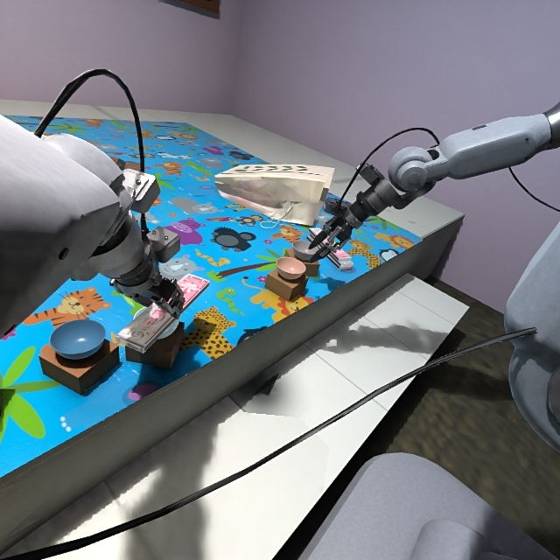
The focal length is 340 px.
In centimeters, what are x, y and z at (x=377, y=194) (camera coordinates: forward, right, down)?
(74.9, 21.8, -19.0)

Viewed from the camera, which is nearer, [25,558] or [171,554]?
[25,558]

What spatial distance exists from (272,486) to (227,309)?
391mm

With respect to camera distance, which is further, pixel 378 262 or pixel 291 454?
pixel 378 262

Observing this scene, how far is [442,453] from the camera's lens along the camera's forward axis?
1110 mm

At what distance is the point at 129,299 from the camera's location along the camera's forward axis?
2.454ft

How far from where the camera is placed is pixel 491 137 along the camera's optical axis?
25.41 inches

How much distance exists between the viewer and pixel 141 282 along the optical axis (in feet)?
1.404

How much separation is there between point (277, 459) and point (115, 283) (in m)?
0.541

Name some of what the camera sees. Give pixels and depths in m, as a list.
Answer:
- brown box [300, 283]: 0.872 m
- white bag [286, 188]: 1.296 m

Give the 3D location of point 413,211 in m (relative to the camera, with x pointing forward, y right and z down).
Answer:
(1.779, 0.707, -0.364)

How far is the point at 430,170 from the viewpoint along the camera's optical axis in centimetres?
69.4

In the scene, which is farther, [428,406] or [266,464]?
[428,406]

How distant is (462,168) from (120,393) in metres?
0.769

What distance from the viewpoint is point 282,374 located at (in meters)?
0.958

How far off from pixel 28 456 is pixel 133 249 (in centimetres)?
34.6

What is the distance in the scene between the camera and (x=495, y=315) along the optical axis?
1.943 m

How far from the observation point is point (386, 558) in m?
0.601
